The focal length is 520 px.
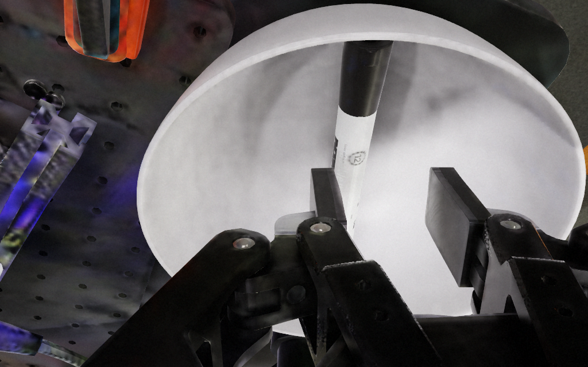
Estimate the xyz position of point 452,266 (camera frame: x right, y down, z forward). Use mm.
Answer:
(45, 24, 149)

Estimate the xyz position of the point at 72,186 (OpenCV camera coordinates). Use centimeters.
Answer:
(-11.5, 0.1, 27.3)

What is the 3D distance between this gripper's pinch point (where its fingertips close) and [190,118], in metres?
0.089

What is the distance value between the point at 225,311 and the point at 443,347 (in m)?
0.058

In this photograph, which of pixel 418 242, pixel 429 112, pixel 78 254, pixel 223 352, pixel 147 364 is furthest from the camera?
pixel 78 254

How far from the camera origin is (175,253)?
9.18 inches

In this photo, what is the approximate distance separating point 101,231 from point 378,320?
0.243 meters

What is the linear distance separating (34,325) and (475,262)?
13.31 inches

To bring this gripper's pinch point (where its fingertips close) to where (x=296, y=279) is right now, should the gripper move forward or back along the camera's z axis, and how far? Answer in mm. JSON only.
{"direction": "back", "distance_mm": 51}

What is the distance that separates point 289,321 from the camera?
267mm

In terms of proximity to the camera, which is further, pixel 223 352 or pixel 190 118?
pixel 190 118

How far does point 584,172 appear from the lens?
0.609 feet

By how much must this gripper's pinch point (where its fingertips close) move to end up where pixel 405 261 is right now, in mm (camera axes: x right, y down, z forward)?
(31, 38, 106)

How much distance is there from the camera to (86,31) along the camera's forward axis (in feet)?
0.620

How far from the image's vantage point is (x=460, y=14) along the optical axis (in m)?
0.217

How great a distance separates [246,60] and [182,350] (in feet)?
0.309

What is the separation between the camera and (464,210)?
0.459ft

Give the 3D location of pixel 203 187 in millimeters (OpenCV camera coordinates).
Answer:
(-43, 2, 251)

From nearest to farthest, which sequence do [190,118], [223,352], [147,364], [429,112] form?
1. [147,364]
2. [223,352]
3. [190,118]
4. [429,112]

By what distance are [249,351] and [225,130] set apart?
0.456 ft

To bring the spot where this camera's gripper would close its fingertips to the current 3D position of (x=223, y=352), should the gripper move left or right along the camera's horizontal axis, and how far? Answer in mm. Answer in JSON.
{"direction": "left", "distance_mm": 44}

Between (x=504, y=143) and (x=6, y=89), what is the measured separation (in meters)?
0.221

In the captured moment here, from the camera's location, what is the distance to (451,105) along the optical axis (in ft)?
0.777

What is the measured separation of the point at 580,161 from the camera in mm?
182

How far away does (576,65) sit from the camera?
47.42 inches

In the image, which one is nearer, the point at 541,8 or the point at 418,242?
the point at 541,8

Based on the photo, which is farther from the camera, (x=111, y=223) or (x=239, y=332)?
(x=111, y=223)
